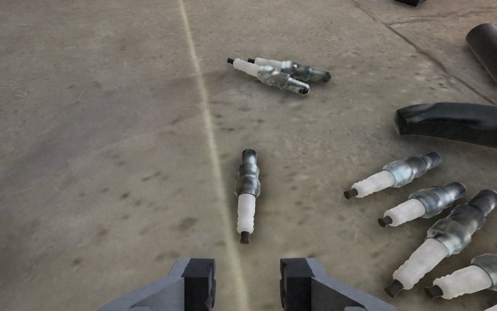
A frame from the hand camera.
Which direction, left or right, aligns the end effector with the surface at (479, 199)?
Pretty sure it's right.
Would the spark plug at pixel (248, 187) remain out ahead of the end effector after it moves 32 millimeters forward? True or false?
true
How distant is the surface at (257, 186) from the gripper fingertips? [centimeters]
The gap is 6.2 centimeters.
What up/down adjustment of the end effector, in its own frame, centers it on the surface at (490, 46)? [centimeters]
Go 15.8 centimeters up.
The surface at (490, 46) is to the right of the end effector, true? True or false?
true
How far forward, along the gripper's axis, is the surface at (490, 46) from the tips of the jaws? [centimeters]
14.7 centimeters forward.
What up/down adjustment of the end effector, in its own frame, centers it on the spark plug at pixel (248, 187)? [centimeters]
Move 2.8 centimeters up.
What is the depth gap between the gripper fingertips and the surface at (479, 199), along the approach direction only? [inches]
1.9 inches.
